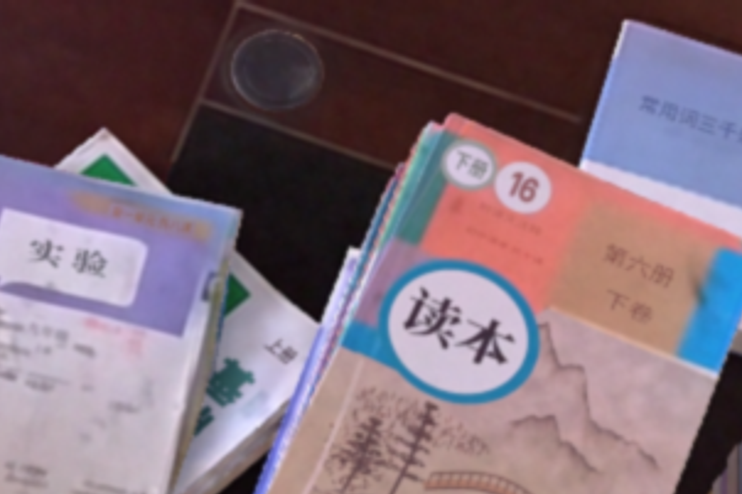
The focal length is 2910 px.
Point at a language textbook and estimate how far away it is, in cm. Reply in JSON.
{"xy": [568, 384], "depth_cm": 147.9}
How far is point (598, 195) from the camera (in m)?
1.526
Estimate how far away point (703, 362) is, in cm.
149.0
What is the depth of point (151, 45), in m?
1.821
